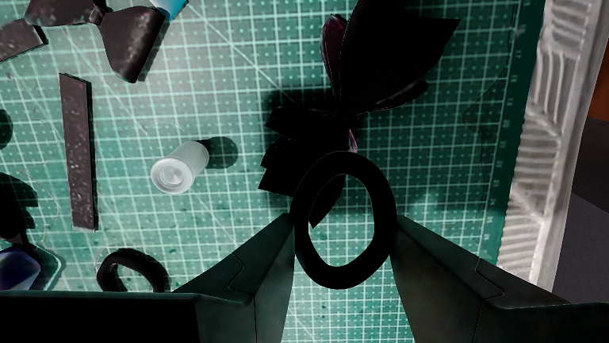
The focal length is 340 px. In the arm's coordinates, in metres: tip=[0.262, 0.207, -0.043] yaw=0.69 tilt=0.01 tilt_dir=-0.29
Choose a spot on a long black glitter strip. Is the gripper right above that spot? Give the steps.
Long black glitter strip: pixel (77, 119)
Going straight down, the gripper lands at: (331, 185)
Offset right in the image ≈ -0.118 m
Offset up in the image ≈ 0.024 m
Image right, in the arm's axes = (cos(yaw), sin(yaw)) = (cos(0.69), sin(0.69)) = (0.771, 0.637)
Image up, in the arm's axes = (-sin(yaw), cos(yaw)) = (-0.637, 0.771)
Move = offset right * image right + offset up * image up = -0.118 * (0.771, 0.637) + 0.024 * (-0.637, 0.771) = (-0.106, -0.057) m
New position = tip + move = (0.262, 0.207) + (-0.106, -0.057) = (0.156, 0.150) m
Length of the move = sqrt((-0.106)^2 + (-0.057)^2) = 0.120 m
Lined up (within 0.02 m)? 0.120 >= 0.02, so no
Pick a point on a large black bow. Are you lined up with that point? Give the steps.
Large black bow: pixel (374, 29)
Going straight down, the gripper lands at: (331, 185)
Offset right in the image ≈ 0.014 m
Offset up in the image ≈ 0.062 m
Image right, in the arm's axes = (cos(yaw), sin(yaw)) = (cos(0.69), sin(0.69)) = (0.771, 0.637)
Image up, in the arm's axes = (-sin(yaw), cos(yaw)) = (-0.637, 0.771)
Move = offset right * image right + offset up * image up = 0.014 * (0.771, 0.637) + 0.062 * (-0.637, 0.771) = (-0.029, 0.057) m
New position = tip + move = (0.262, 0.207) + (-0.029, 0.057) = (0.233, 0.264) m
Length of the move = sqrt((-0.029)^2 + 0.057^2) = 0.064 m
Lined up (within 0.02 m)? 0.064 >= 0.02, so no
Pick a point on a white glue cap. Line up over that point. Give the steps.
White glue cap: pixel (184, 171)
Going straight down, the gripper lands at: (331, 185)
Offset right in the image ≈ -0.060 m
Offset up in the image ≈ 0.008 m
Image right, in the arm's axes = (cos(yaw), sin(yaw)) = (cos(0.69), sin(0.69)) = (0.771, 0.637)
Image up, in the arm's axes = (-sin(yaw), cos(yaw)) = (-0.637, 0.771)
Move = offset right * image right + offset up * image up = -0.060 * (0.771, 0.637) + 0.008 * (-0.637, 0.771) = (-0.051, -0.032) m
New position = tip + move = (0.262, 0.207) + (-0.051, -0.032) = (0.211, 0.175) m
Length of the move = sqrt((-0.051)^2 + (-0.032)^2) = 0.060 m
Already lined up (within 0.02 m)? 0.060 >= 0.02, so no
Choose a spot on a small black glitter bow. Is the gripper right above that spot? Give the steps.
Small black glitter bow: pixel (128, 45)
Going straight down, the gripper lands at: (331, 185)
Offset right in the image ≈ -0.086 m
Offset up in the image ≈ 0.056 m
Image right, in the arm's axes = (cos(yaw), sin(yaw)) = (cos(0.69), sin(0.69)) = (0.771, 0.637)
Image up, in the arm's axes = (-sin(yaw), cos(yaw)) = (-0.637, 0.771)
Move = offset right * image right + offset up * image up = -0.086 * (0.771, 0.637) + 0.056 * (-0.637, 0.771) = (-0.102, -0.012) m
New position = tip + move = (0.262, 0.207) + (-0.102, -0.012) = (0.160, 0.195) m
Length of the move = sqrt((-0.102)^2 + (-0.012)^2) = 0.103 m
Lined up (within 0.02 m)? 0.103 >= 0.02, so no
